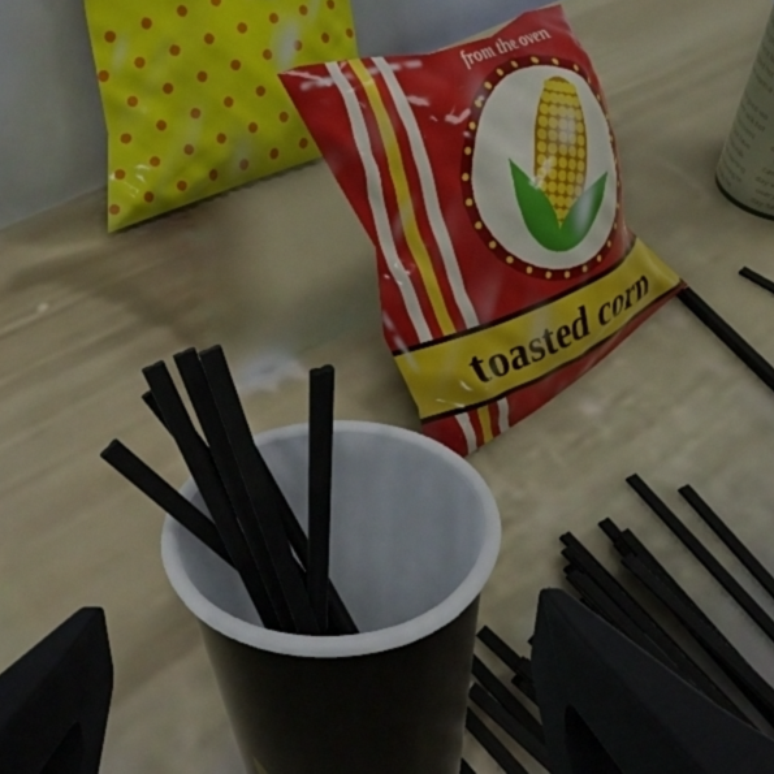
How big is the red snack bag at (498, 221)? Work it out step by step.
Physical size ~ 13.0 cm
Opposite edges: (430, 53), (566, 387)
Size in pixels = sqrt((566 - 430)**2 + (387 - 53)**2) = 361 px
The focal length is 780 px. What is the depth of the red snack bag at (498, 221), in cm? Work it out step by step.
Distance from the camera = focal length * physical size / size in pixels = 780 * 13.0 / 361 = 28.1 cm
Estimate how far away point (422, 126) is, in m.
0.247
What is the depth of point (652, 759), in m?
0.073
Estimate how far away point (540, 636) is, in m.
0.106
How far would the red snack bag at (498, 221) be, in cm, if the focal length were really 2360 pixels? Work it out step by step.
Distance from the camera = focal length * physical size / size in pixels = 2360 * 13.0 / 361 = 85.0 cm
